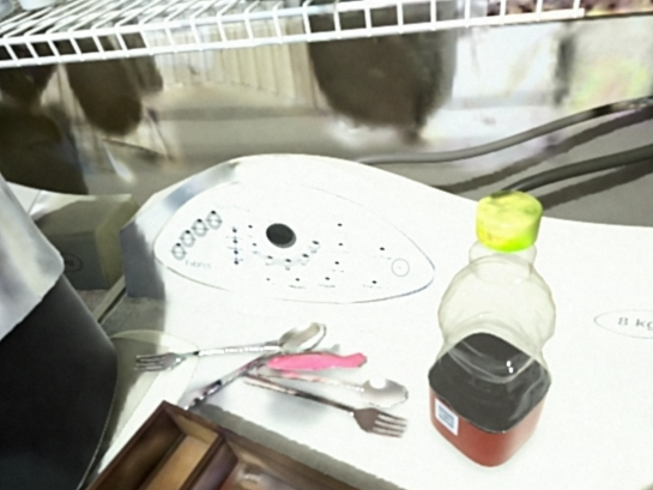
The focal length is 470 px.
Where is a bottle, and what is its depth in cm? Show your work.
Pixel: (485, 320)
Edge pixels: (437, 318), (552, 337)
Size in pixels = sqrt((552 - 437)^2 + (337 - 318)^2) = 117 px
True size ≈ 7.7 cm
Depth = focal length * true size / size in pixels = 470 * 7.7 / 117 = 30.9 cm
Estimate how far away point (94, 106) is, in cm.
85.8
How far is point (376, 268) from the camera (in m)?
0.509
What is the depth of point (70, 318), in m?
0.444
